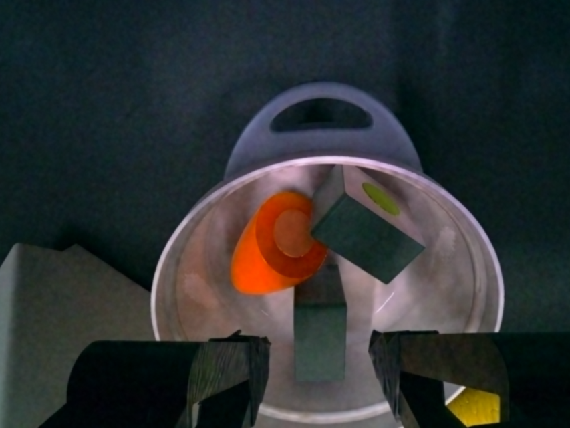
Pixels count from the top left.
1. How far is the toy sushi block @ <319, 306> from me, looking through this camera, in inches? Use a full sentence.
The range from the camera to the toy sushi block @ <319, 306> is 5.8 inches.
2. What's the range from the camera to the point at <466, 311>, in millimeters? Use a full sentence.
From where the picture was taken, the point at <466, 311> is about 138 millimeters away.
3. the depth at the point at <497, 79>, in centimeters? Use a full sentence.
Looking through the camera, the point at <497, 79> is about 14.9 centimeters away.
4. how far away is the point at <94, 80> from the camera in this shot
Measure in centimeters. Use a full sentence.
Relative to the camera, the point at <94, 80> sits at a depth of 15.6 centimeters.
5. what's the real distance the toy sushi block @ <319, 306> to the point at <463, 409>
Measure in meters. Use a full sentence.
The point at <463, 409> lies at a distance from the toy sushi block @ <319, 306> of about 0.110 meters.
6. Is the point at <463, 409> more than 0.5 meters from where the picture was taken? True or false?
false
